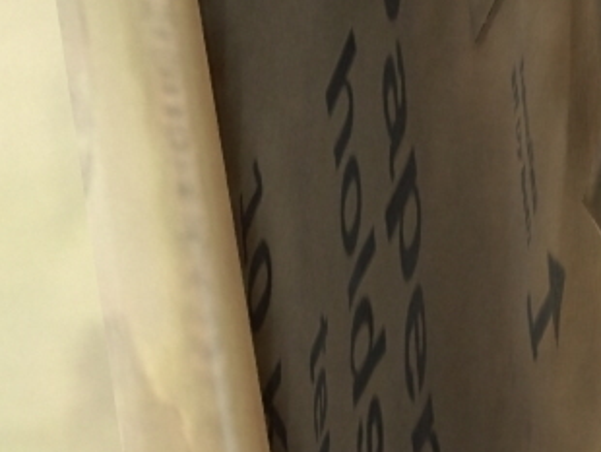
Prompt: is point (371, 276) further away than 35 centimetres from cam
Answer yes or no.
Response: Yes

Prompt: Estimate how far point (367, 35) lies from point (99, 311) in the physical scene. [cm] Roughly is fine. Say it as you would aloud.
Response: Thirteen centimetres

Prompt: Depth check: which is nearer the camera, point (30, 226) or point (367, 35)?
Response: Point (30, 226)

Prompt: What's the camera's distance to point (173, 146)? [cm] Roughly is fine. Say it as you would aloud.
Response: Seventy-two centimetres

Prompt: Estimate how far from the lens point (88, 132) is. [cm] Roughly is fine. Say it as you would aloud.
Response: Seventy-two centimetres

